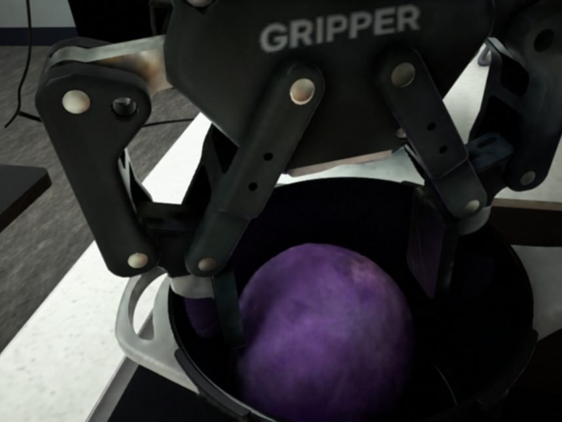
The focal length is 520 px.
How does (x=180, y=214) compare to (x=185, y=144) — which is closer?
(x=180, y=214)

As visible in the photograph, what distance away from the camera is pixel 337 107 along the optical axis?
0.430 ft

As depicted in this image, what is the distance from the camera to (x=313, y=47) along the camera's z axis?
0.12m

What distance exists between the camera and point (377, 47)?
0.407 feet

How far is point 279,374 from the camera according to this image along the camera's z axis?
0.560 ft

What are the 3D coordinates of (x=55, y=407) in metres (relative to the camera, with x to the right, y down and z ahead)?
(-0.102, 0.089, 0.234)

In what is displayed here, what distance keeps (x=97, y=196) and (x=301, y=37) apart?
0.06 m

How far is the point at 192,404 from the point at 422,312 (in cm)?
10.9

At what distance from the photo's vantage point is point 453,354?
8.68 inches

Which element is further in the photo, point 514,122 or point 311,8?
point 514,122

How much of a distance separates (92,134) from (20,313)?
63.98 inches

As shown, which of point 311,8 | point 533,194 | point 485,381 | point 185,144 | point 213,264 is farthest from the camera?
point 185,144

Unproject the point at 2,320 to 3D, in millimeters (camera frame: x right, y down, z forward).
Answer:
(-815, 319, 1518)

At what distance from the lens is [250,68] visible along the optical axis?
0.392ft

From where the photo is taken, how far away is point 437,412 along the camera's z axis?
0.688ft

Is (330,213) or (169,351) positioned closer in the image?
(169,351)

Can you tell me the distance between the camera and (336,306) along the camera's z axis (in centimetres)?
17.8

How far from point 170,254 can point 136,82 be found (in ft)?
0.17

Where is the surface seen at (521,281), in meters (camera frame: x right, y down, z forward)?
(0.075, 0.022, 0.160)

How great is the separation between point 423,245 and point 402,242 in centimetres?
3.4

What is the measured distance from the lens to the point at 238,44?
115 millimetres

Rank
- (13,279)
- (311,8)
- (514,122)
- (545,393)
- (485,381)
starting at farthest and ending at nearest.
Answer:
(13,279) > (545,393) > (485,381) > (514,122) > (311,8)
